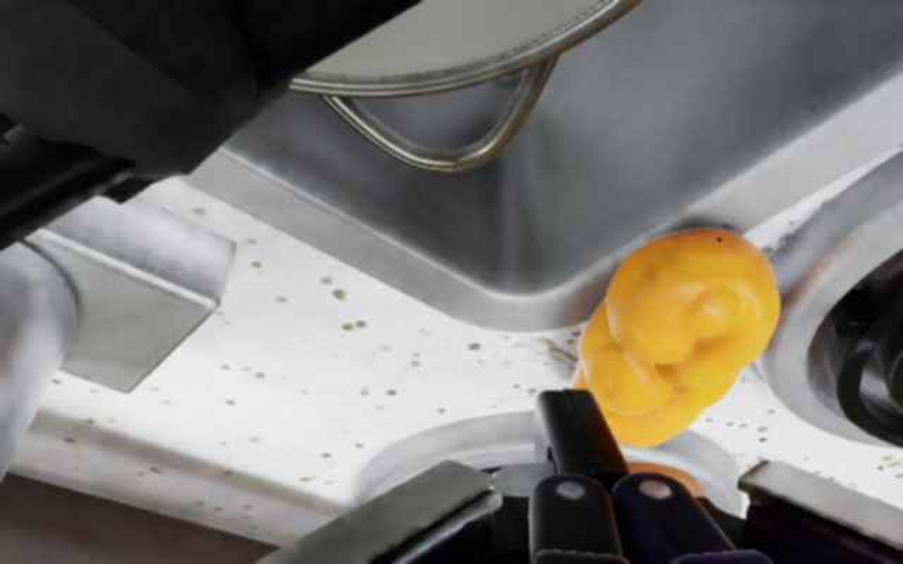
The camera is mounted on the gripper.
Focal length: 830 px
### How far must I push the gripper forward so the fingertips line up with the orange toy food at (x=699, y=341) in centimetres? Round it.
Roughly 1cm

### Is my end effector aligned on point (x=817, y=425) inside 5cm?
No

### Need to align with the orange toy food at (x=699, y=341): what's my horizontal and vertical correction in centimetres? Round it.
Right 3cm, up 2cm

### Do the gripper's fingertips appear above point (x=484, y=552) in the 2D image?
Yes

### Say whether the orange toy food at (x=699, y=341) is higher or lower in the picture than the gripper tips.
Higher

